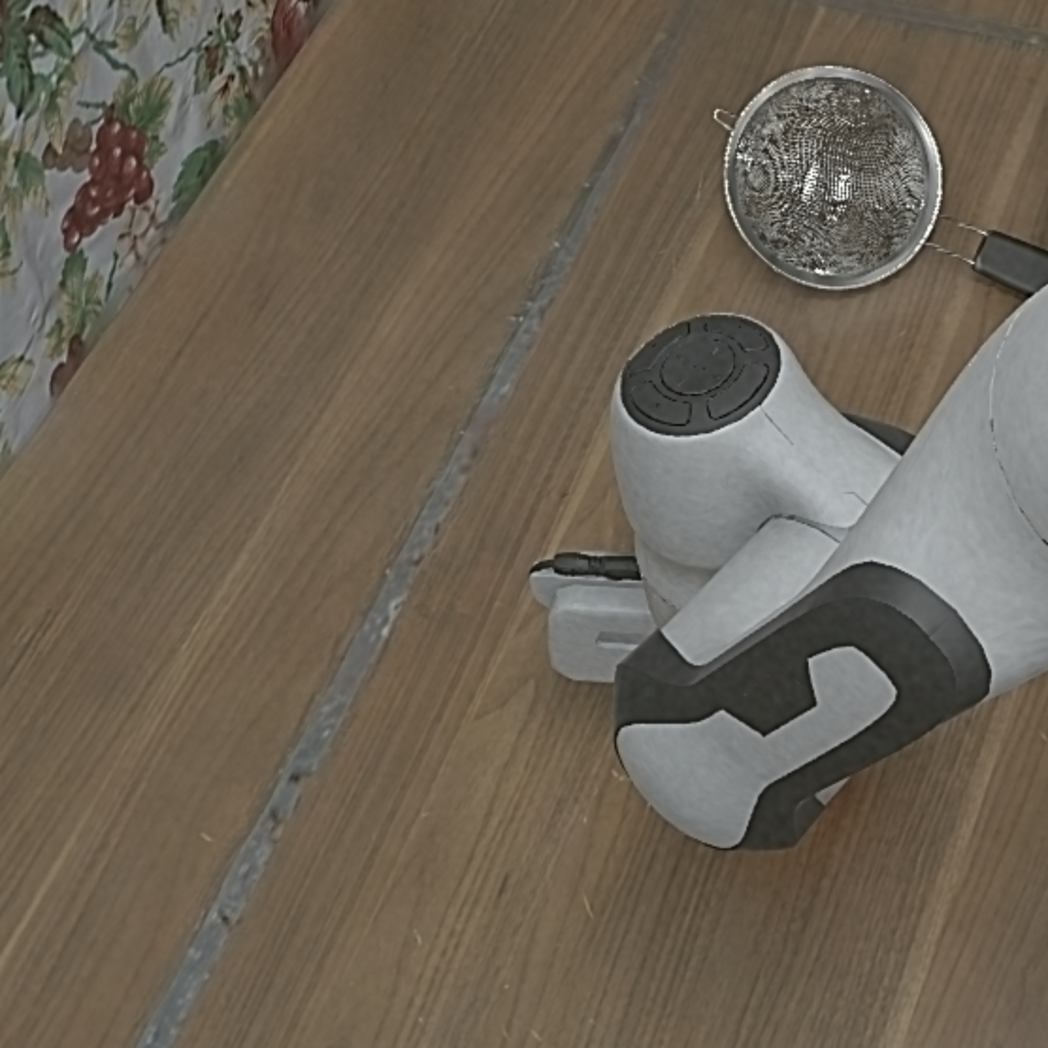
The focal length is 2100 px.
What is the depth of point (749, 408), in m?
0.848
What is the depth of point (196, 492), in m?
1.265
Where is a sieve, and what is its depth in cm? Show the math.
Position in the image: (1024, 268)
Endpoints: (801, 283), (936, 145)
Size in the image = sqrt((936 - 801)^2 + (283 - 145)^2) = 193 px
Real size ≈ 12.4 cm
Distance from the camera = focal length * real size / size in the image = 2100 * 12.4 / 193 = 134.9 cm
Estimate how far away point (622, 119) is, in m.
1.441
